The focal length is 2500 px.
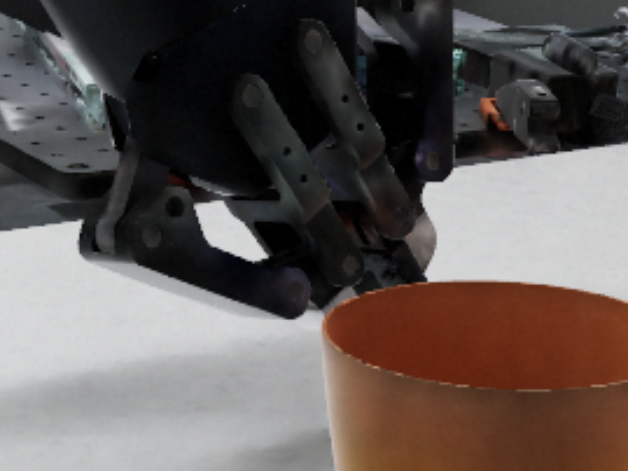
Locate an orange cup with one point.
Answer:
(437, 409)

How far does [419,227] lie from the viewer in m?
0.702

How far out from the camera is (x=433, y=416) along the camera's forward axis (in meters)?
0.504

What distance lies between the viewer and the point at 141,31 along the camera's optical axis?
633mm

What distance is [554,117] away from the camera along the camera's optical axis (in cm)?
128.2

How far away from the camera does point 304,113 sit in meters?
0.673

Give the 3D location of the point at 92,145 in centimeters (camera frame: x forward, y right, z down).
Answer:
(129.1, -11.3, -4.6)

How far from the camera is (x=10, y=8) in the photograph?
1.478 meters

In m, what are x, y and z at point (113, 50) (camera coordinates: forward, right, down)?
(0.640, -0.051, -0.047)

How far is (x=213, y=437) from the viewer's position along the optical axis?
694 mm

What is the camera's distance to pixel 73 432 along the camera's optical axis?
2.279 feet
